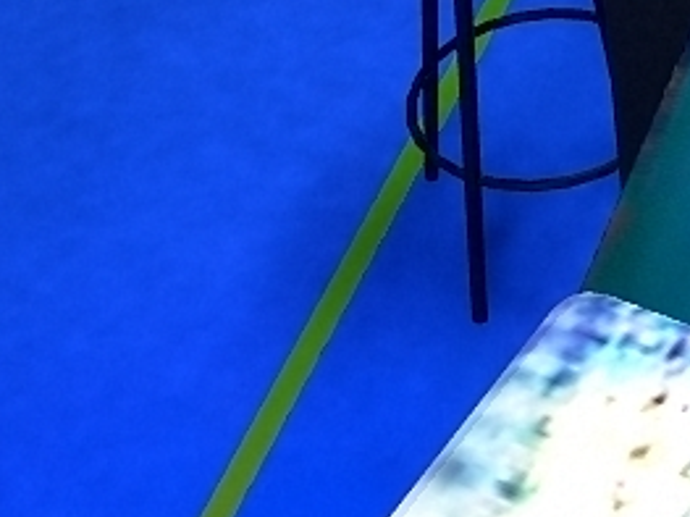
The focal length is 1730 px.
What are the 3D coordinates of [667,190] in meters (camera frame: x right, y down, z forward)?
(0.165, -0.035, 0.876)

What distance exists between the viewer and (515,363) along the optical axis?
0.60 meters

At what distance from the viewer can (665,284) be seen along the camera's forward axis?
83.1 centimetres

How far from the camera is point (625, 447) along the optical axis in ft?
1.84

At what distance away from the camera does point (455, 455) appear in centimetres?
57.3

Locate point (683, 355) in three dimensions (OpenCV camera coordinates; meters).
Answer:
(0.116, 0.033, 0.585)

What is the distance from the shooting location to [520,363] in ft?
1.96

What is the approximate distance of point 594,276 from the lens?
33.19 inches

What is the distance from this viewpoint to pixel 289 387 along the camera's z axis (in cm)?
182.8

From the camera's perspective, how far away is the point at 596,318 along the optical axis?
0.60 meters

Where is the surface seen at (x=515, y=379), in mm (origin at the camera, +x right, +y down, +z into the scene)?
(59, 42, 592)

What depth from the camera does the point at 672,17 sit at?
1215 mm
